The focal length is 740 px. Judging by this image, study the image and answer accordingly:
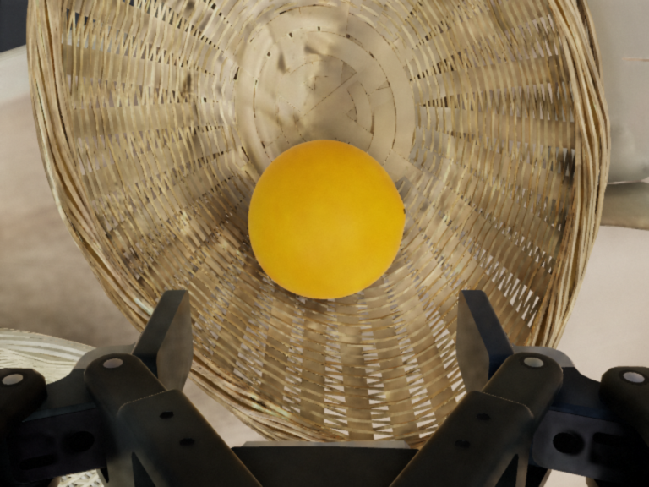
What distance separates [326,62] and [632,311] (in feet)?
0.541

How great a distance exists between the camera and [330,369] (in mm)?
320

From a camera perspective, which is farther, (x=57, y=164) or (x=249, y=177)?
(x=249, y=177)

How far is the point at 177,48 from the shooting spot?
0.872 ft

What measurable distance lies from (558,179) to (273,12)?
0.118m

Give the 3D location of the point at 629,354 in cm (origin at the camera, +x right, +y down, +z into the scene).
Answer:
(13.1, 4.8, 31.6)

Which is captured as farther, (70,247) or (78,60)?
(70,247)

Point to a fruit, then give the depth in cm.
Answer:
[329,218], 24.2 cm

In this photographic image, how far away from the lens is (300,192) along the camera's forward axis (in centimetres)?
24.4

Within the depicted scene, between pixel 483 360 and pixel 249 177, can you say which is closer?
pixel 483 360

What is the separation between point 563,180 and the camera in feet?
0.815

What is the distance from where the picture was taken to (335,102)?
0.280 meters

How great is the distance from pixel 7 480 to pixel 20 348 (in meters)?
0.118

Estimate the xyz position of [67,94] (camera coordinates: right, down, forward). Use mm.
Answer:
(-81, -47, 232)

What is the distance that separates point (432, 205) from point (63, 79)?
0.469ft

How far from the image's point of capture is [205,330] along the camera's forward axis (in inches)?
10.35

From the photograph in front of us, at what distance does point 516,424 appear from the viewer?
12.5 cm

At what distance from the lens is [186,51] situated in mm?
270

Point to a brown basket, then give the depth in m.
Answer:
(300,107), 0.281 m
